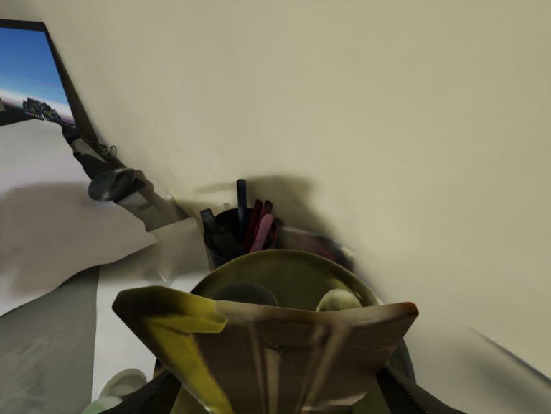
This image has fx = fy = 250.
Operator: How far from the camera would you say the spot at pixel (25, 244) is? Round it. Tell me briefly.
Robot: About 35 cm.
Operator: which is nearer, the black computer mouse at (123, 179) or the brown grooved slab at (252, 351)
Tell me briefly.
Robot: It looks like the brown grooved slab is nearer.
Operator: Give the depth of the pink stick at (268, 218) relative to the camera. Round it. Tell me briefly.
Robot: Looks like 24 cm.
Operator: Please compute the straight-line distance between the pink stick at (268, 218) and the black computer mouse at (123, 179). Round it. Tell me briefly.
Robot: Straight line: 34 cm.
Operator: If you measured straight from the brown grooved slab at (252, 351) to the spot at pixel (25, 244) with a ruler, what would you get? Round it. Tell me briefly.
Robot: My estimate is 45 cm.
